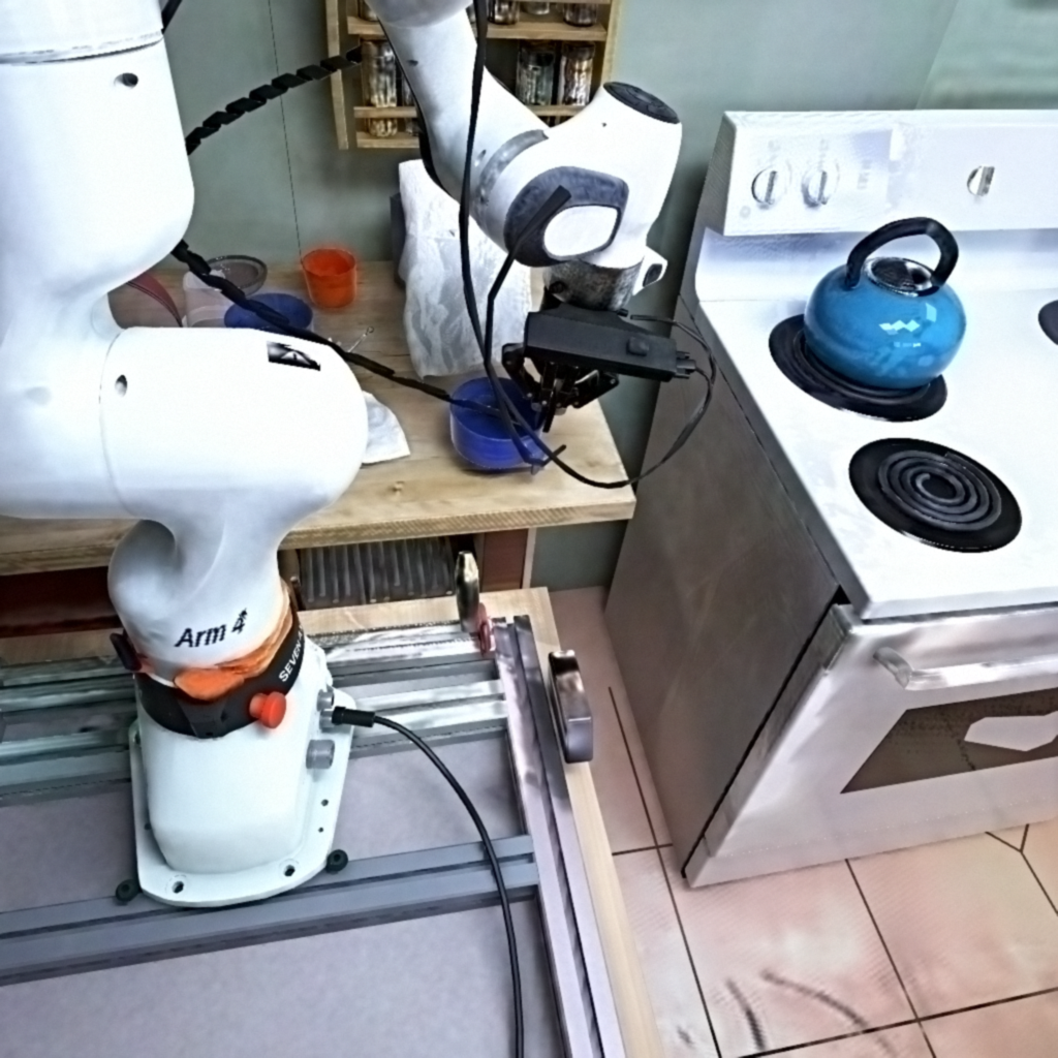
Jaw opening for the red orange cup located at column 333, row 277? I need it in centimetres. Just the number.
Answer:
6.7
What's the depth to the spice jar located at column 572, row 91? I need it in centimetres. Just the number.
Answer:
102.8
